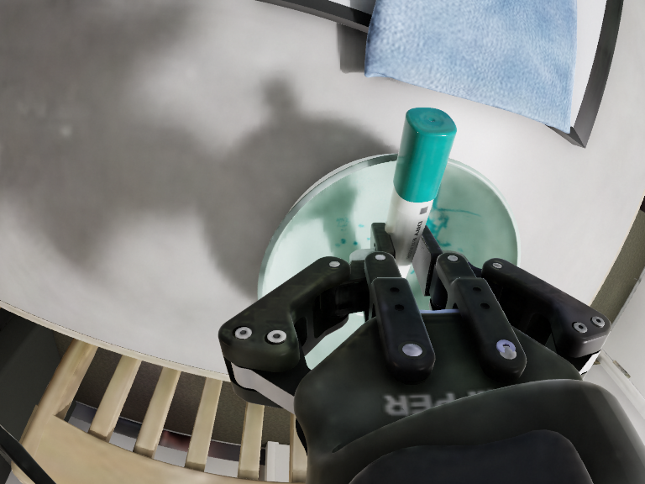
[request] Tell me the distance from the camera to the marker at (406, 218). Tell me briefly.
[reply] I'd say 13.7 cm.
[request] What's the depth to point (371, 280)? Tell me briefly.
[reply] Roughly 11.3 cm from the viewpoint.
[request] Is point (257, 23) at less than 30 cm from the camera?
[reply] yes
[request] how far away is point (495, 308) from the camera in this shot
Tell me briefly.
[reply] Around 8.9 cm.
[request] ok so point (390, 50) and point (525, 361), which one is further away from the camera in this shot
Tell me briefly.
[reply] That would be point (390, 50).
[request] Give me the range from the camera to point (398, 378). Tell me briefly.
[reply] I'd say 7.4 cm.
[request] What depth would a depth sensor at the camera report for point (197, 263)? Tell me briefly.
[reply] Its depth is about 23.5 cm.
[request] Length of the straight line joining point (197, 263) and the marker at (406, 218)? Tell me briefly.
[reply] About 16.4 cm apart.
